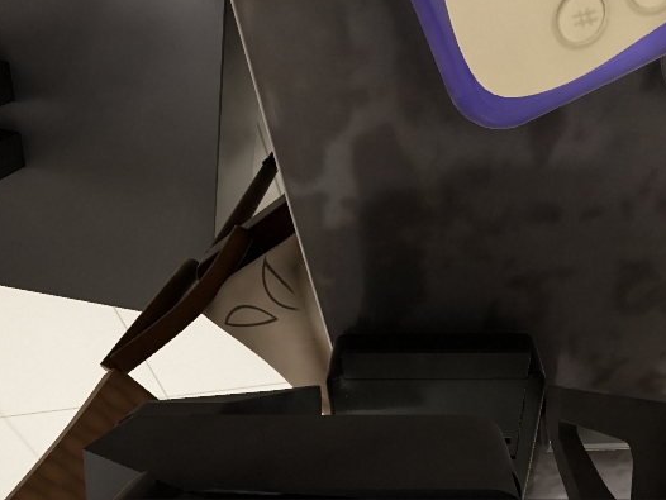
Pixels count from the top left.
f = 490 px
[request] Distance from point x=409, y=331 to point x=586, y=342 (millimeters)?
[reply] 68
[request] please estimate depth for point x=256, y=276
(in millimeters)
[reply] 503
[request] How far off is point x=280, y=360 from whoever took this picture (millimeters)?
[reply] 542
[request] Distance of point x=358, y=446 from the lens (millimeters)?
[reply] 82
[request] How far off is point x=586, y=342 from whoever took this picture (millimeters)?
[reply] 174
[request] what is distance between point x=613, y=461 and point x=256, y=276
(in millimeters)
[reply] 364
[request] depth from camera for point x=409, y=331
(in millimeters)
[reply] 183
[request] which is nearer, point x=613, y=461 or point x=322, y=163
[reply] point x=322, y=163
